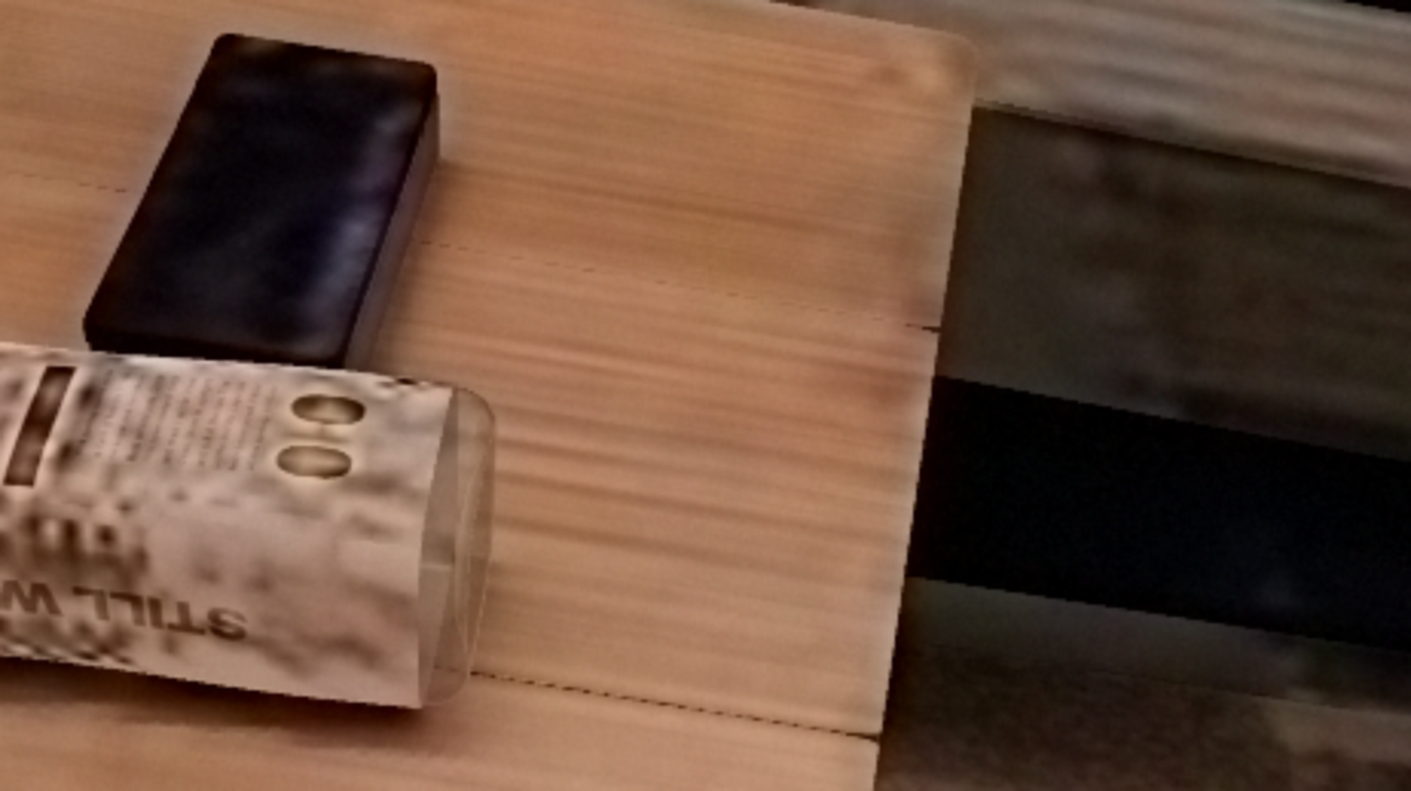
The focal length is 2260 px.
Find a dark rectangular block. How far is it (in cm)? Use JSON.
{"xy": [239, 187], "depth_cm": 56.2}
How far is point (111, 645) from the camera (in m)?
0.473
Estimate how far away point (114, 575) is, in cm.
45.7
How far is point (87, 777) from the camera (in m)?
0.469
